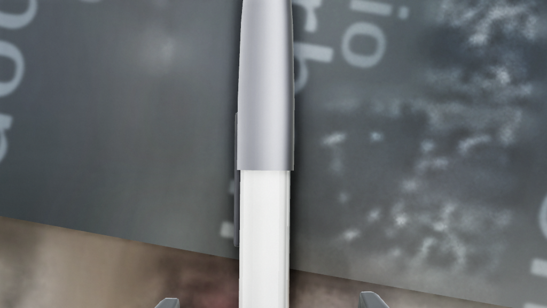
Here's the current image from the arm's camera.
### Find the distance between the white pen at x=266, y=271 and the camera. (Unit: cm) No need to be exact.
11 cm.

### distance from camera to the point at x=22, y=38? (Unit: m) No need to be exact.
0.12 m.

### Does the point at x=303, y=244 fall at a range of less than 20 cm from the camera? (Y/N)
Y.

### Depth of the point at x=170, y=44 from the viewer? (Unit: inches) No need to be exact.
5 in.

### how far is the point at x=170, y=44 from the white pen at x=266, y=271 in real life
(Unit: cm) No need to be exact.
5 cm.

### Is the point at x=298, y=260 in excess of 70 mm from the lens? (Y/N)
Y.

